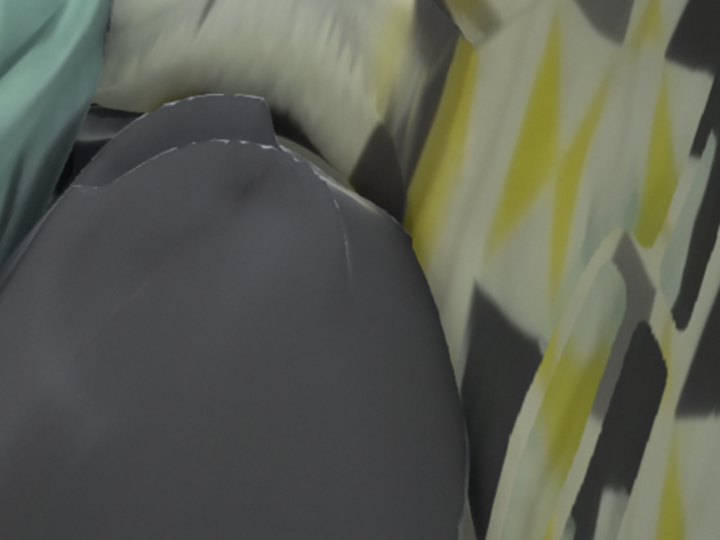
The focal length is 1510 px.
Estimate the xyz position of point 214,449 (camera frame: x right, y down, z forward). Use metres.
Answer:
(-0.031, 0.038, 0.324)

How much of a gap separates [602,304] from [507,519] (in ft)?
0.193

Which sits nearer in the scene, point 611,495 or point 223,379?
point 223,379

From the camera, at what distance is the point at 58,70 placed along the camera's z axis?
0.352m

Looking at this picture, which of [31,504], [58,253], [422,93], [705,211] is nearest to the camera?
[31,504]

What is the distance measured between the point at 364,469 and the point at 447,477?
1.10 inches

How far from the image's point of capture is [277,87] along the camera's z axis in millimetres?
375

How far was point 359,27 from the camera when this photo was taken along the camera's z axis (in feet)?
1.195

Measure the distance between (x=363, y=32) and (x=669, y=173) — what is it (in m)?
0.090

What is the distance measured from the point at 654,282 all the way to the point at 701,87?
55mm

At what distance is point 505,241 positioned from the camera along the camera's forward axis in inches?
14.50

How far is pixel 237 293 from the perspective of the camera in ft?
1.080

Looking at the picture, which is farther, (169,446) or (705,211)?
(705,211)

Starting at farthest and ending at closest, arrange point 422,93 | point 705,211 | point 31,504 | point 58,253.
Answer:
1. point 705,211
2. point 422,93
3. point 58,253
4. point 31,504

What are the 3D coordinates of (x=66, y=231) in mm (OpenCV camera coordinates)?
(-66, -9, 342)

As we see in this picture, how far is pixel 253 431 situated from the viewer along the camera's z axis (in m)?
0.328

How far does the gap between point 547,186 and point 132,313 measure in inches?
4.34

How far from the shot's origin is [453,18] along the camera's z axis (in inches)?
14.52

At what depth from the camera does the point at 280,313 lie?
33.2 centimetres

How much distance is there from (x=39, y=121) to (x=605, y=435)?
0.158 metres

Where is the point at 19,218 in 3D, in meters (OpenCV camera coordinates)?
(-0.079, -0.012, 0.353)

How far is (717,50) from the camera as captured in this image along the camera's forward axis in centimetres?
40.2

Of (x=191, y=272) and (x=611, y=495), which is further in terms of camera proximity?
(x=611, y=495)
